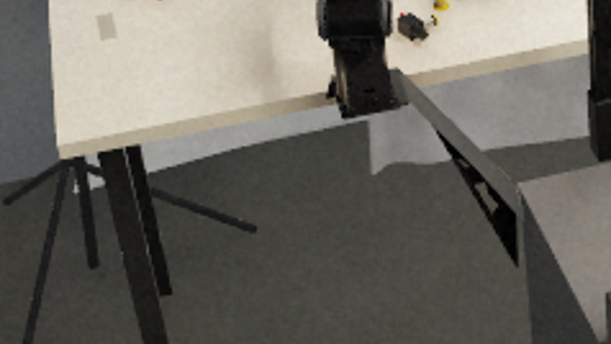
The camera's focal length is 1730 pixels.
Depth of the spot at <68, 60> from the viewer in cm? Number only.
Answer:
257
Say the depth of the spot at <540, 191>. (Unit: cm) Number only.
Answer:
231
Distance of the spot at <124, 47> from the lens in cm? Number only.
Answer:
258
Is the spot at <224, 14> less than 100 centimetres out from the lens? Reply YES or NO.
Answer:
NO
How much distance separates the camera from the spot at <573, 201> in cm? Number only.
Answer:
228
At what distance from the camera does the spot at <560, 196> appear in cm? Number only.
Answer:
230
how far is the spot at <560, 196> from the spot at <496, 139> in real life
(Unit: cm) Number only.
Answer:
115
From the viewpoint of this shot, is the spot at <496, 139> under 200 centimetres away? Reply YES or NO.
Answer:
NO
